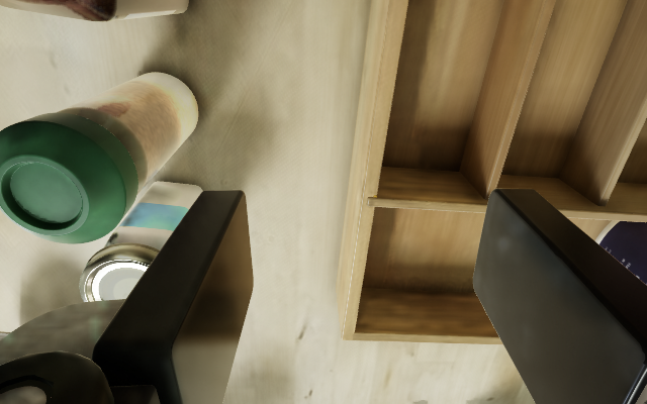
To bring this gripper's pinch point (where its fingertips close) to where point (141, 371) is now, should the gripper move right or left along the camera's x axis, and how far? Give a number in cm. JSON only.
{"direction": "left", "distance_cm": 2.4}

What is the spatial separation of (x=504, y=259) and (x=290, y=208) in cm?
20.3

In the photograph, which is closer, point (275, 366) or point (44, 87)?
point (44, 87)

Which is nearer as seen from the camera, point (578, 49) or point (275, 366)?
point (578, 49)

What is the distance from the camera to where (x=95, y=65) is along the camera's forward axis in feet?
0.702

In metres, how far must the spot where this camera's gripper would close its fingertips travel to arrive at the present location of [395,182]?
0.149

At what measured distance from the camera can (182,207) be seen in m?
0.220

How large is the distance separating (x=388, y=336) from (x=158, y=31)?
0.218 meters

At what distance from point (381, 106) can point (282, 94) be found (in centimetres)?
7.0

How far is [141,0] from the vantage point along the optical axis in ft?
0.461

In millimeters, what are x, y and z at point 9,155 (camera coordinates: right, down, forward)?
(-92, -14, 115)

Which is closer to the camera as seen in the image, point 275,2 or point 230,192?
point 230,192

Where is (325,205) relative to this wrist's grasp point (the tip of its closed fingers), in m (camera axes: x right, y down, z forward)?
(-0.006, -0.003, 0.184)

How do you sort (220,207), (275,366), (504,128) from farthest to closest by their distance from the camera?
(275,366), (504,128), (220,207)

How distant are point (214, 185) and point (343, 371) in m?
0.193

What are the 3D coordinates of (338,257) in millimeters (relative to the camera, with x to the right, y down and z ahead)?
(10, 39, 278)

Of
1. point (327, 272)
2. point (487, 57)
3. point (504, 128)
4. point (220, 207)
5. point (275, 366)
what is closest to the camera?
point (220, 207)

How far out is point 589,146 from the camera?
222 mm

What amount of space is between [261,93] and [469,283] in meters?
0.193

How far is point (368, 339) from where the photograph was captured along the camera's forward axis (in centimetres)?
24.4

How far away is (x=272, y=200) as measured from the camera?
255mm

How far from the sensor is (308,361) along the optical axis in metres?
0.323

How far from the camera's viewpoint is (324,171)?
9.74 inches

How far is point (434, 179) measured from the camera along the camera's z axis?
228 millimetres

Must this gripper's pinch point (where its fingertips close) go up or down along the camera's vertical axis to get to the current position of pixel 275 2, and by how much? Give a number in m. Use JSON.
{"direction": "up", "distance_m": 0.109}

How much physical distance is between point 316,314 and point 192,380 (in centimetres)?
26.8

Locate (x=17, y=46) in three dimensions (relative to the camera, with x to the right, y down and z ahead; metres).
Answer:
(-0.162, -0.082, 0.208)
